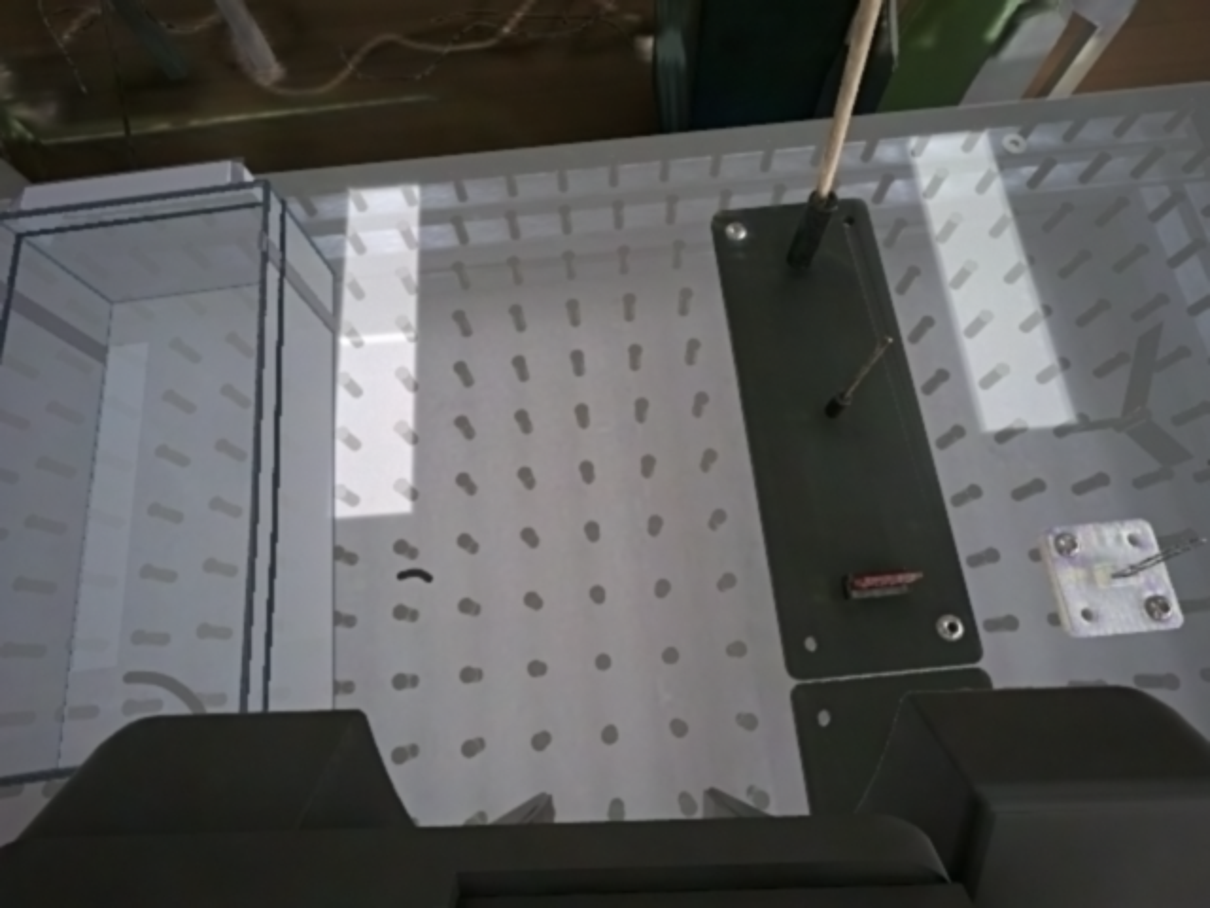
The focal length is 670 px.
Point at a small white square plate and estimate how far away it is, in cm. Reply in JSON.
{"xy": [1084, 572], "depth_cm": 24.4}
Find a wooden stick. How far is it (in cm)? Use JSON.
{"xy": [846, 101], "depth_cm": 21.2}
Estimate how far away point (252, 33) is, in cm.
128.7
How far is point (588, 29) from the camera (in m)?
1.365
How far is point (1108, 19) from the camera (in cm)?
63.5
